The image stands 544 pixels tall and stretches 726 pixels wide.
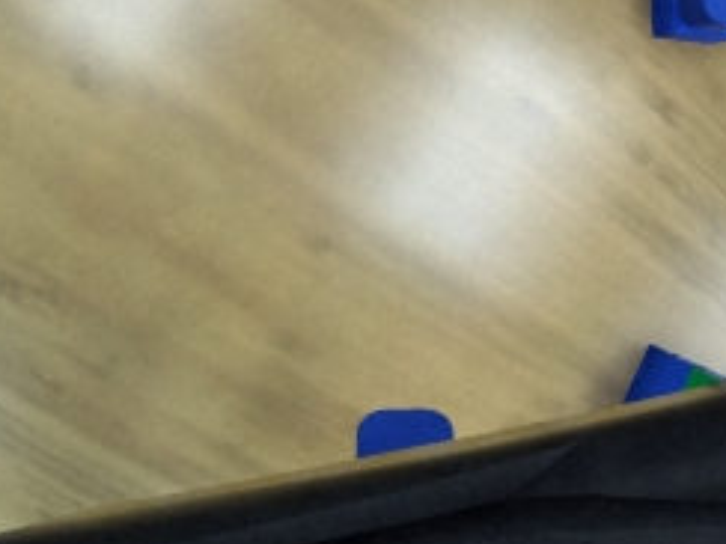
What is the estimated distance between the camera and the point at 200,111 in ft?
0.89

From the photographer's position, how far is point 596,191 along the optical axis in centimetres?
29.7

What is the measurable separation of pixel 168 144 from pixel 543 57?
0.15 m

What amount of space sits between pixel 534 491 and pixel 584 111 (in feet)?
0.96

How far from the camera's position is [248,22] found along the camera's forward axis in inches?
10.60

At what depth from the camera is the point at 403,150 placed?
28.4 cm

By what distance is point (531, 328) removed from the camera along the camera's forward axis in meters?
0.30

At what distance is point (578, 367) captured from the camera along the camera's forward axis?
0.31 meters

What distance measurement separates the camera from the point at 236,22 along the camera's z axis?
269 mm

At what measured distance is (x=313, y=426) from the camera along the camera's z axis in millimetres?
298

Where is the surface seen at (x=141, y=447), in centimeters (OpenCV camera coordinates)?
(-9.3, 7.1, 29.0)

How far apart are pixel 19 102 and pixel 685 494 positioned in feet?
0.96

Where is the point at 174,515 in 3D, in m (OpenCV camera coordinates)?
(-0.007, 0.009, 0.025)

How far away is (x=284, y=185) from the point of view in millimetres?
281

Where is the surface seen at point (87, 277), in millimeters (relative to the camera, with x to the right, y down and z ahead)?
(-108, 1, 276)
